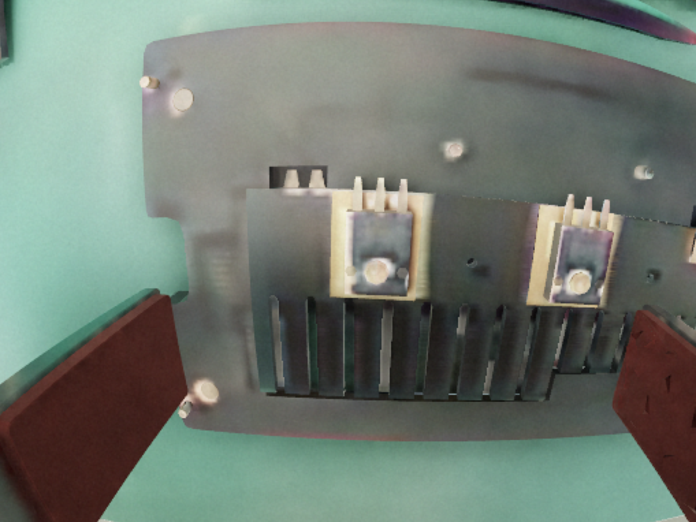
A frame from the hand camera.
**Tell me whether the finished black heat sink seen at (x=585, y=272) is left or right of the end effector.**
right

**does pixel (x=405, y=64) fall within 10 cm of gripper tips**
yes

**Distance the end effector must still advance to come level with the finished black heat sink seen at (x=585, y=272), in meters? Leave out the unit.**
0.037

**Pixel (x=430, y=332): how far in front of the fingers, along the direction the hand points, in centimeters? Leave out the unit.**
4.2

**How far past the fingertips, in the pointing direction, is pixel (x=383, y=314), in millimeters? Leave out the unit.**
45

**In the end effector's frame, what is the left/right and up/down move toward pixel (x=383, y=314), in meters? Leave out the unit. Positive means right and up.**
-0.005, -0.010

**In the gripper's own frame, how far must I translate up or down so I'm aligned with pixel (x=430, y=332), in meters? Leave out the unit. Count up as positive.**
-0.015

